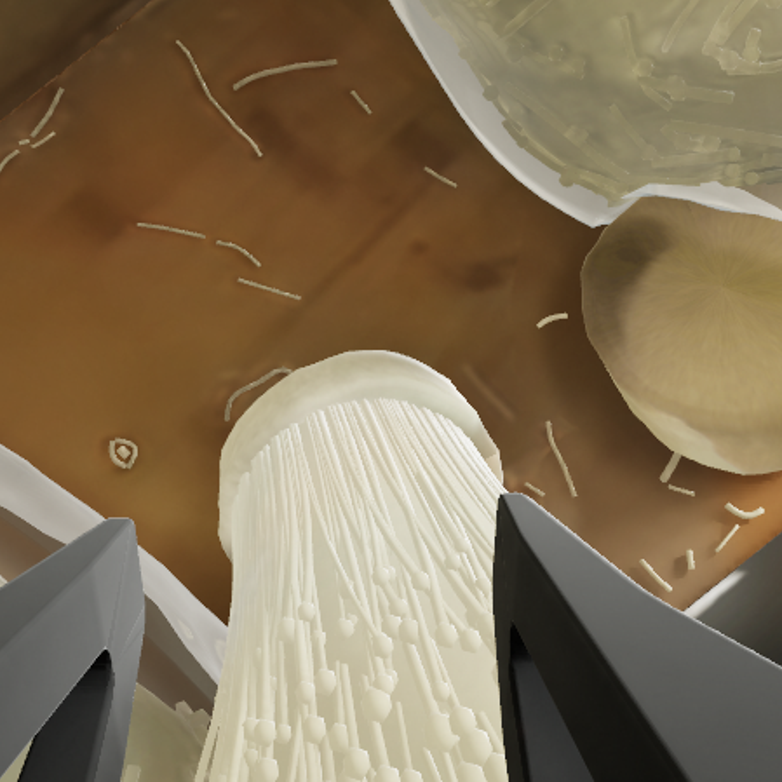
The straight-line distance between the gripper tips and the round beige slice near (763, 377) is 20.7cm.
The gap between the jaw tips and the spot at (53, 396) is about 22.4cm.
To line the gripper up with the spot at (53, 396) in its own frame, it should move 9.1cm to the left and 8.7cm down.
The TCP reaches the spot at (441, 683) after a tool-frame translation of 1.6cm to the right, 4.3cm down and 2.3cm forward.
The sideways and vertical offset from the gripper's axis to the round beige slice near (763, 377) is 11.2cm to the right and 6.7cm down.
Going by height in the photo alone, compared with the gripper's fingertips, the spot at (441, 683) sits lower.
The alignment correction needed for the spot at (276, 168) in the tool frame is 2.6cm to the left and 3.6cm down.
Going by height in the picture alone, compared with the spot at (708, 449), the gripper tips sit lower.
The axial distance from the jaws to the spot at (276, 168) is 24.7cm.
